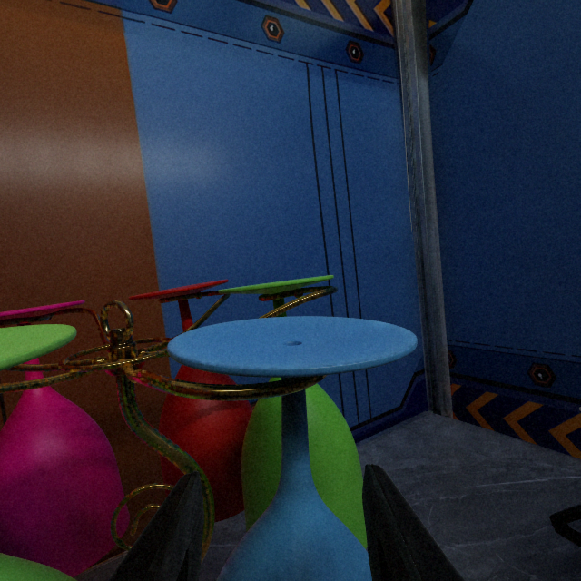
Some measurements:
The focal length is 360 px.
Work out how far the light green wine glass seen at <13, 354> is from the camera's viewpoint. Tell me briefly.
7.8 cm or so.
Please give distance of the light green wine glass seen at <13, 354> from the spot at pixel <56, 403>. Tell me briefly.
That's roughly 20.0 cm.
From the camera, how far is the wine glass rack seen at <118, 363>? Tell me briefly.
16.0 cm from the camera.
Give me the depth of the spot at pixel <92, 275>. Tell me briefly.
49.6 cm from the camera.
